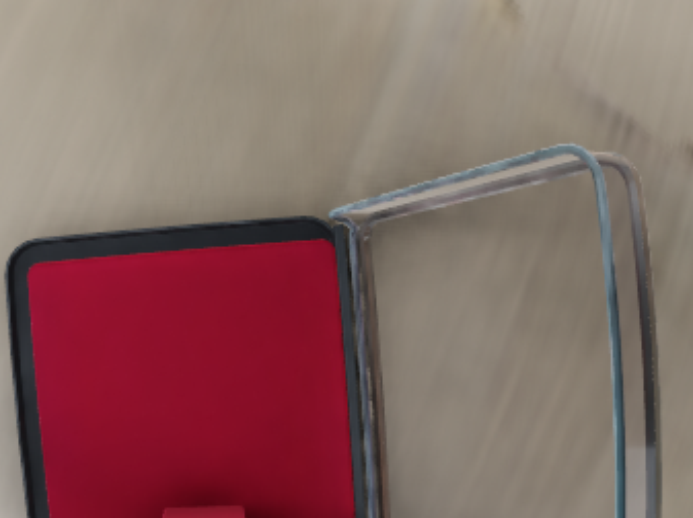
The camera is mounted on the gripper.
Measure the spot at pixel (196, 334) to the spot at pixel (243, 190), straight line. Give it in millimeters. Looks like 37 mm.
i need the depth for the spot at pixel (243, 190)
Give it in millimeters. Roughly 189 mm.
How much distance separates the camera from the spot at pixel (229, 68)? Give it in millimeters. The camera is 191 mm from the spot at pixel (229, 68).
